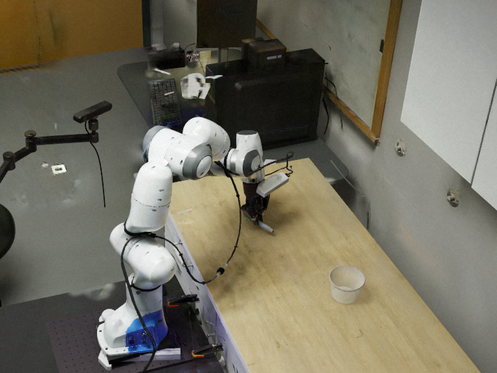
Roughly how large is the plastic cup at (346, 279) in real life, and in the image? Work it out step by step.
Real size ≈ 12.4 cm
Opposite edges: (335, 300), (353, 267)
Apparent size = √((353 - 335)² + (300 - 267)²) = 38 px
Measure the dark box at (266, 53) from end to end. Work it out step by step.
Real size ≈ 16.7 cm
Opposite edges: (247, 56), (285, 51)
Apparent size = √((285 - 247)² + (56 - 51)²) = 38 px
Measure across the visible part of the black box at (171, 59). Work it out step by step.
Real size ≈ 20.3 cm
Opposite edges: (147, 62), (185, 58)
Apparent size = √((185 - 147)² + (62 - 58)²) = 38 px
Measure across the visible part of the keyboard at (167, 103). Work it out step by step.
Real size ≈ 13.5 cm
Opposite edges: (151, 106), (178, 102)
Apparent size = √((178 - 151)² + (106 - 102)²) = 27 px
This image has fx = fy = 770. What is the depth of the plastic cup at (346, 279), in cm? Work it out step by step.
Depth = focal length × real size / apparent size = 770 × 12.4 / 38 = 251.3 cm
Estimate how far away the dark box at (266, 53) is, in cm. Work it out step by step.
Depth = focal length × real size / apparent size = 770 × 16.7 / 38 = 338.4 cm
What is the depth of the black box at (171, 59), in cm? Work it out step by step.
Depth = focal length × real size / apparent size = 770 × 20.3 / 38 = 411.3 cm
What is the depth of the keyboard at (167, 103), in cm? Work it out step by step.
Depth = focal length × real size / apparent size = 770 × 13.5 / 27 = 385.0 cm
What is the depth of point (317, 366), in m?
2.282
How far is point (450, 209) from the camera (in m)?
2.915
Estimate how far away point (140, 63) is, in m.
4.175
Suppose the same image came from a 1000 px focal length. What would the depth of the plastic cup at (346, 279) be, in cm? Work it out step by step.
Depth = focal length × real size / apparent size = 1000 × 12.4 / 38 = 326.3 cm
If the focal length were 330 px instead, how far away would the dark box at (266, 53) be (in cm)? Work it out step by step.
Depth = focal length × real size / apparent size = 330 × 16.7 / 38 = 145.0 cm
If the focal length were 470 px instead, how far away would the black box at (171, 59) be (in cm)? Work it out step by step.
Depth = focal length × real size / apparent size = 470 × 20.3 / 38 = 251.1 cm
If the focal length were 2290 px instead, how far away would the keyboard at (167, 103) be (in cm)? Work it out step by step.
Depth = focal length × real size / apparent size = 2290 × 13.5 / 27 = 1145.0 cm
